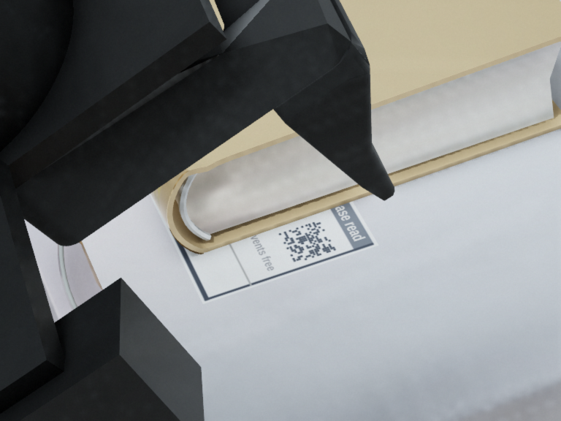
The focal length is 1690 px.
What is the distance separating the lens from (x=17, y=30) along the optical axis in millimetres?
304

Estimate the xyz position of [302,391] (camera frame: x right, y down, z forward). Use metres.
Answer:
(0.008, 0.061, 0.569)

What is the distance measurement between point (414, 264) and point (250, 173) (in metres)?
0.067

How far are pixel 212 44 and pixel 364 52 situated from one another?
0.034m

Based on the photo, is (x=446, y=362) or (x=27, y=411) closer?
(x=27, y=411)

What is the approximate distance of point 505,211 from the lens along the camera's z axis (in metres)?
0.620

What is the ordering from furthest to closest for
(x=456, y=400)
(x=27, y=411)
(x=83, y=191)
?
(x=456, y=400) > (x=83, y=191) > (x=27, y=411)

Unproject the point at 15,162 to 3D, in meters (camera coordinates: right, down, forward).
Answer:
(-0.048, -0.009, 0.309)

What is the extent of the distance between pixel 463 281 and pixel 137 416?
1.144 ft

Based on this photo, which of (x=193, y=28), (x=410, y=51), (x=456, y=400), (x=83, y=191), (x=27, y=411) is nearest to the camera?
(x=27, y=411)

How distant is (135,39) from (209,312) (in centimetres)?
29.4

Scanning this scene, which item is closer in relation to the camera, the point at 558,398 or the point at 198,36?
the point at 198,36

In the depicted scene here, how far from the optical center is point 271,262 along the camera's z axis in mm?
607

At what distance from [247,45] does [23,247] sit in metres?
0.061

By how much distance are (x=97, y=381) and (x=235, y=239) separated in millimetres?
356

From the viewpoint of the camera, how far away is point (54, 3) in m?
0.314

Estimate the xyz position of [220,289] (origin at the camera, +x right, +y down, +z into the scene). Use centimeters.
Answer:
(-2.1, 2.8, 60.0)

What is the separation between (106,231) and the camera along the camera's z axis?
62.0 cm

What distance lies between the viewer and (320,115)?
328mm

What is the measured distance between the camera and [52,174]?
31.5cm

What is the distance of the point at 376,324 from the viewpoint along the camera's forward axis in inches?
23.10

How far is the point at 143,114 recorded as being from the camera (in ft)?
1.031
